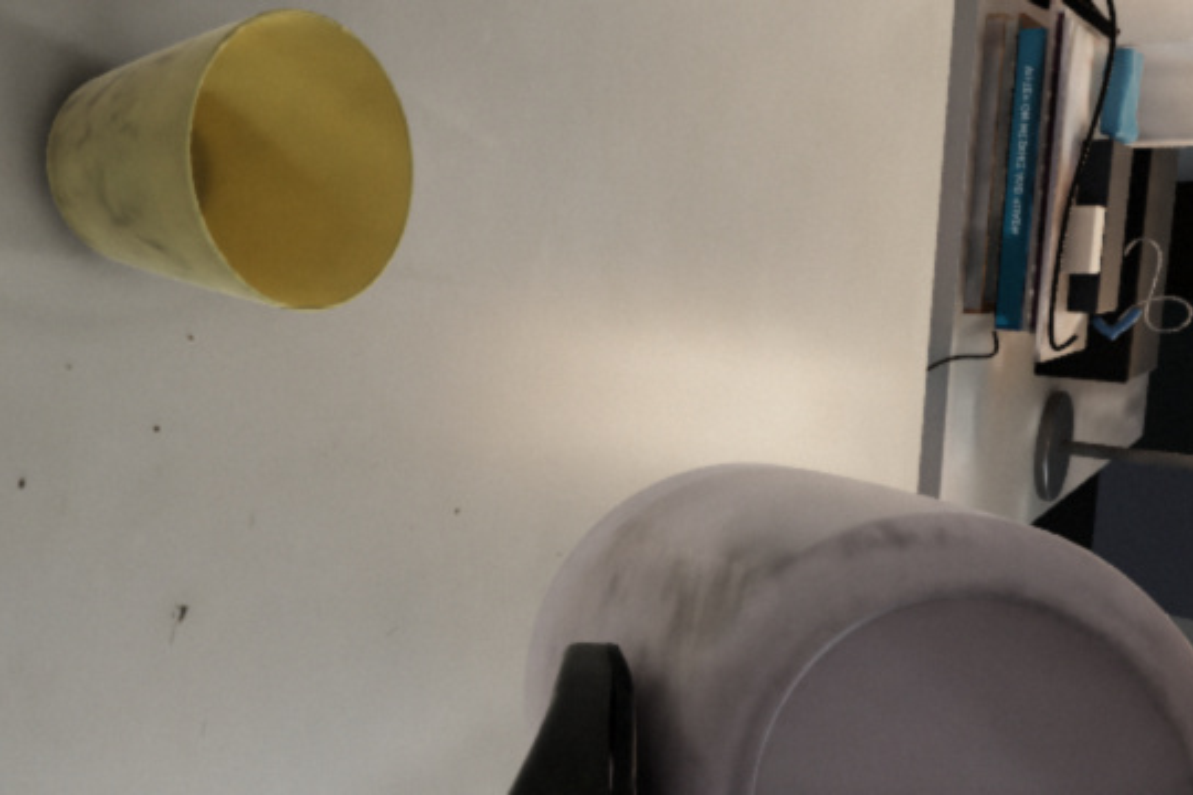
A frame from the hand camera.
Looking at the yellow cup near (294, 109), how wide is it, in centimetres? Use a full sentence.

In reality, the yellow cup near (294, 109) is 10 centimetres wide.

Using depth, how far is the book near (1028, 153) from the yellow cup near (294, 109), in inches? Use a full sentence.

The 3D distance between the book near (1028, 153) and the yellow cup near (294, 109) comes to 33 inches.

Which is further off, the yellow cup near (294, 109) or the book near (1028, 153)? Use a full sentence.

Out of the yellow cup near (294, 109) and the book near (1028, 153), the one further from the camera is the book.

